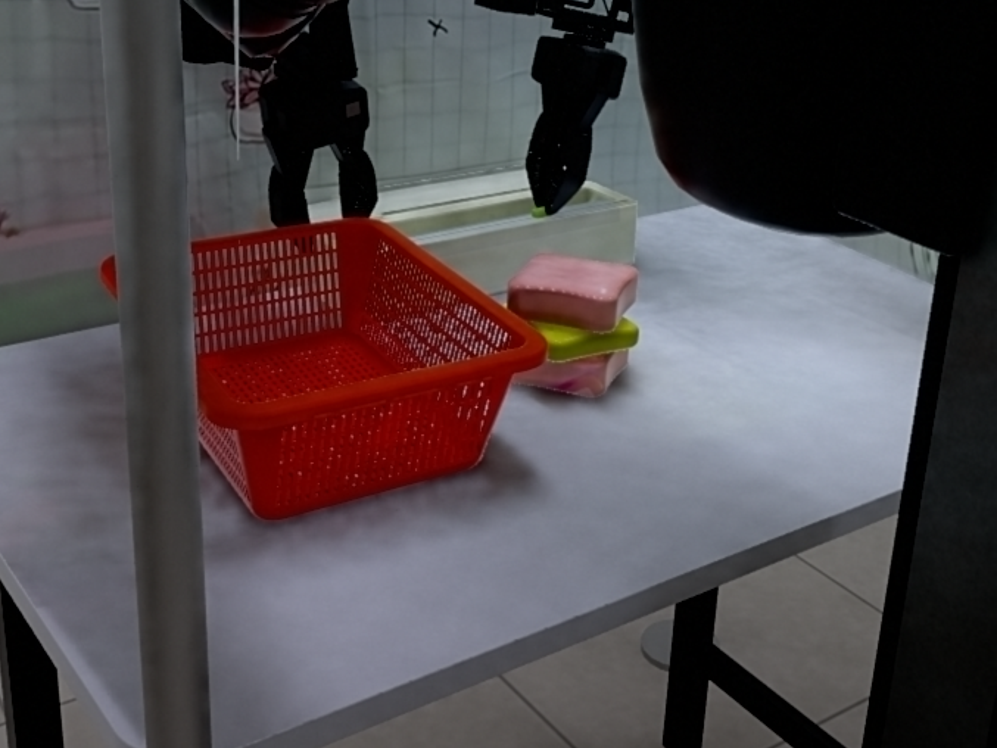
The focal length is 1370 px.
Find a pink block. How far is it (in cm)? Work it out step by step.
Location: (548, 296)
Opposite edges: (508, 283), (634, 302)
Apparent size = √((634 − 508)² + (302 − 283)²) = 127 px
Real size ≈ 11.5 cm
Depth = focal length × real size / apparent size = 1370 × 11.5 / 127 = 124.1 cm
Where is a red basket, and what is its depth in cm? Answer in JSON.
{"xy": [243, 449], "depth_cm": 91.8}
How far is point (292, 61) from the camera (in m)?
1.175
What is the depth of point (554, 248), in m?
1.397
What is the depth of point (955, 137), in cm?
67.3
